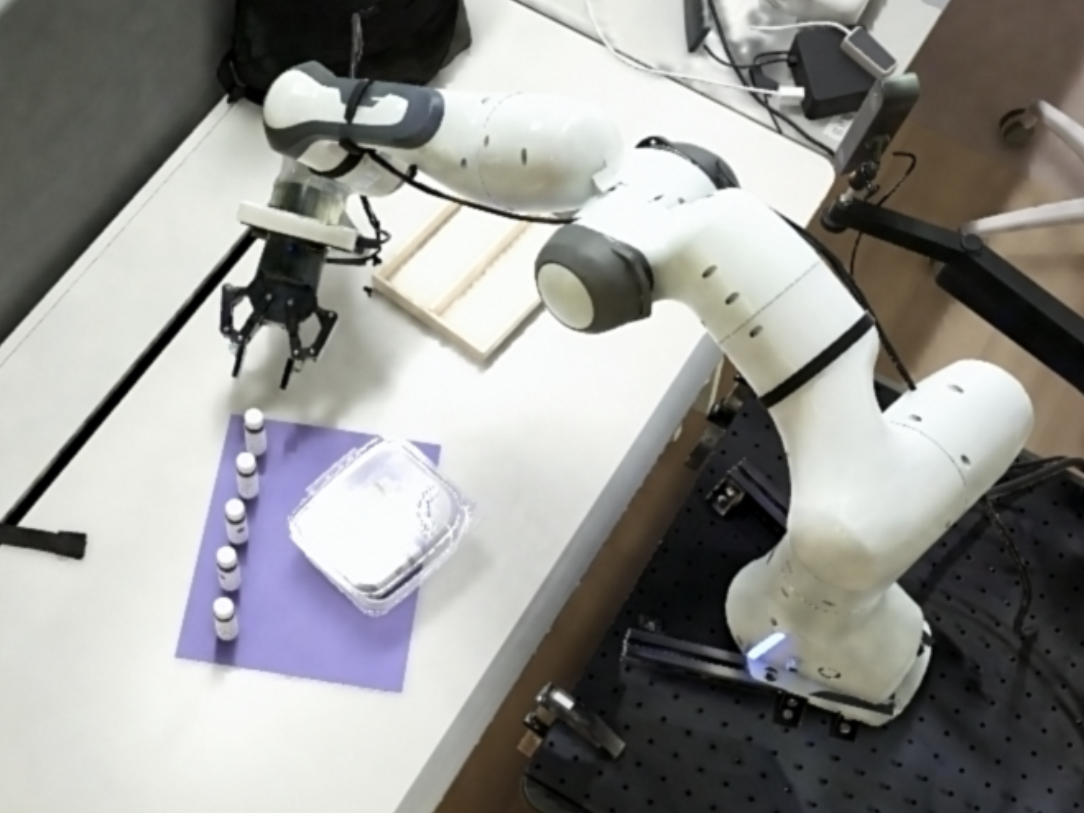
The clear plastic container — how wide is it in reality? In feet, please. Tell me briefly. About 0.6 feet.
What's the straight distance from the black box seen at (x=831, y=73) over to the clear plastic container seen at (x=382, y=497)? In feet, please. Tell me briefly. Roughly 3.0 feet in a straight line.
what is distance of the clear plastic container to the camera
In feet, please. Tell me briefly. About 5.1 feet from the camera.
